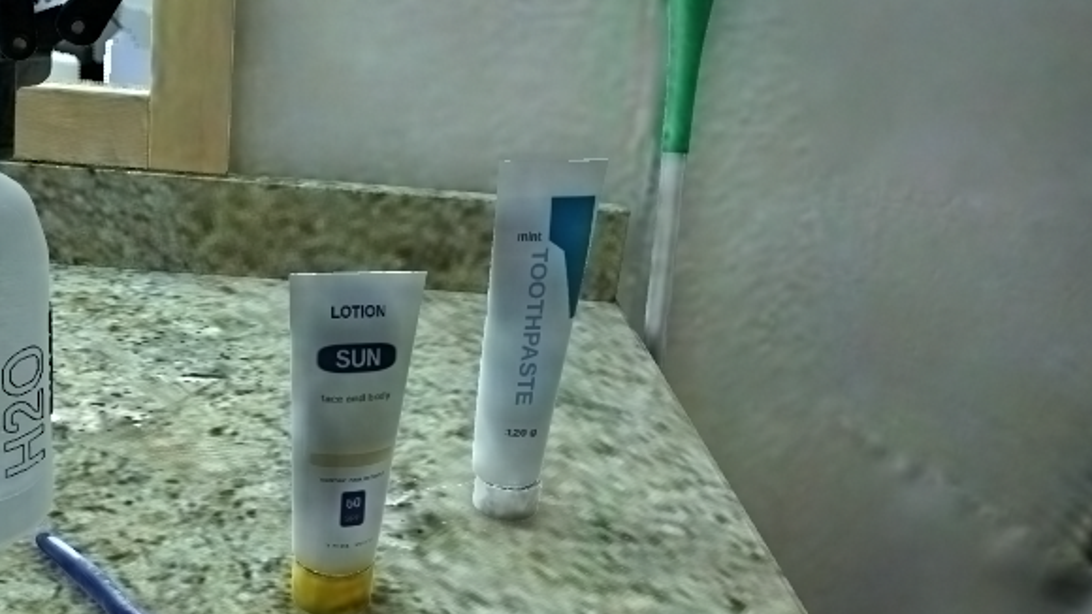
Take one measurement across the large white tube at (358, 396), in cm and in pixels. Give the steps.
True size ≈ 13.8 cm
Opposite edges: (357, 273), (361, 570)
Size in the image = √((361 − 357)² + (570 − 273)²) = 297 px
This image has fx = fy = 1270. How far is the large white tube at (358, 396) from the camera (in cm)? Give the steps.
Depth = focal length × true size / size in the image = 1270 × 13.8 / 297 = 59.0 cm
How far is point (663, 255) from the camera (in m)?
0.951
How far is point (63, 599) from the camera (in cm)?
57.9
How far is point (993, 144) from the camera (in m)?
1.009
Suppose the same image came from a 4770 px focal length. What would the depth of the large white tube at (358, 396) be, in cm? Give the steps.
Depth = focal length × true size / size in the image = 4770 × 13.8 / 297 = 221.6 cm
